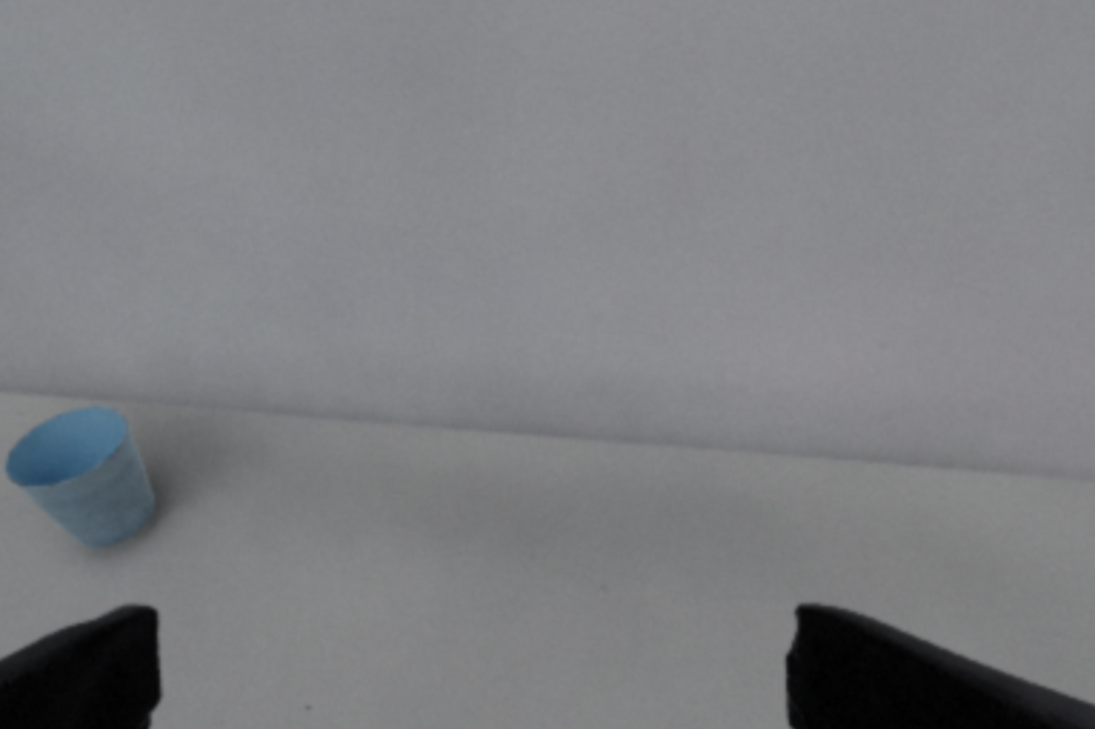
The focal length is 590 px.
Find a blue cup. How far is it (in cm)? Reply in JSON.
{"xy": [58, 453], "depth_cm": 43.0}
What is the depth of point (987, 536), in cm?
40.6
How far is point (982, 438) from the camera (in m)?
0.432
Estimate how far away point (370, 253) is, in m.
0.417
